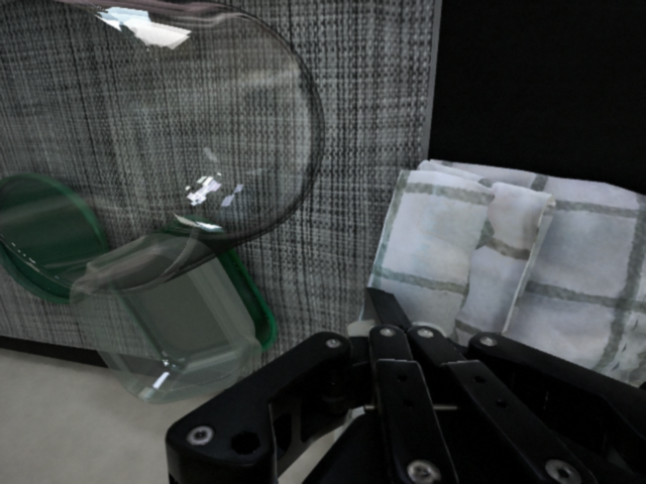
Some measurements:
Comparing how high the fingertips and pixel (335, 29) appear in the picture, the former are lower.
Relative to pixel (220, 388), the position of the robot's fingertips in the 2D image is higher.
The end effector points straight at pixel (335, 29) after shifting 16 millimetres left and 117 millimetres up.
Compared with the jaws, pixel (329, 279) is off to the left.
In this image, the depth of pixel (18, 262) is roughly 256 millimetres.
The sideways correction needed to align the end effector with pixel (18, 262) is 218 millimetres left.
